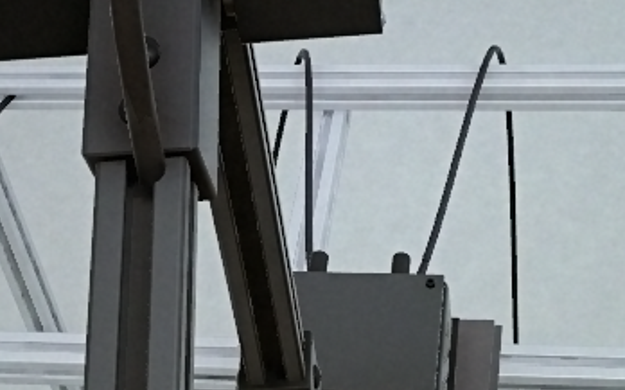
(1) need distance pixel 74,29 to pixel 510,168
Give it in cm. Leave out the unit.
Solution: 69.4
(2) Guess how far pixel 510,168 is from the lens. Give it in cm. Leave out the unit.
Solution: 103.5
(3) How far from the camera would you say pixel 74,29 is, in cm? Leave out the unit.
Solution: 36.7
